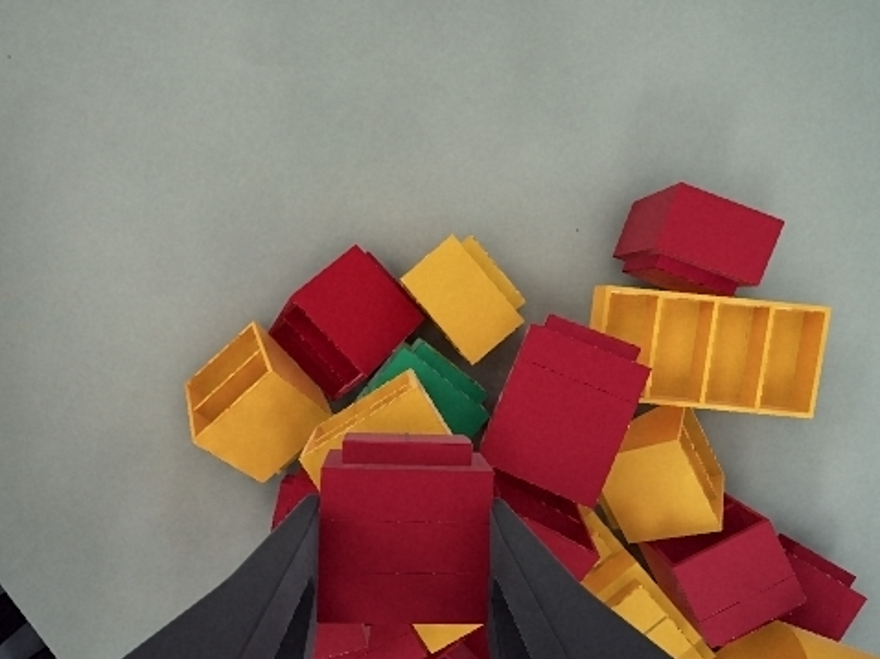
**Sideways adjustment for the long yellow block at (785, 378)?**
113 mm to the right, approximately.

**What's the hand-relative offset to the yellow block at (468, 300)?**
18 mm to the right, 22 mm up and 61 mm forward to get there.

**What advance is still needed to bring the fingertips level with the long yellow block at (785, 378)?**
60 mm or so.

